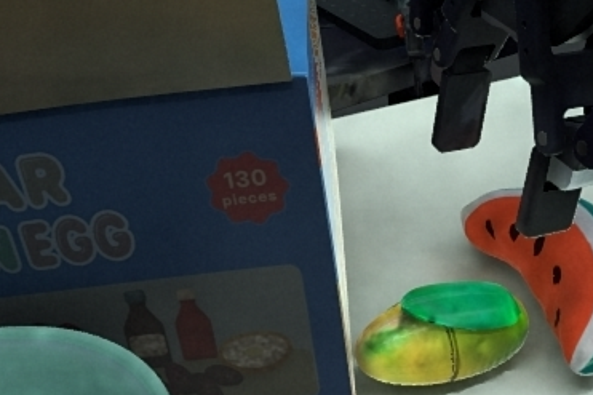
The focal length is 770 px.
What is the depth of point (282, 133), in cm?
26.6
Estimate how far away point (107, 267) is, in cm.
29.1
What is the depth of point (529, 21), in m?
0.250
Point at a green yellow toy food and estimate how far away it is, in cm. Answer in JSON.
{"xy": [427, 325], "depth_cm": 32.3}
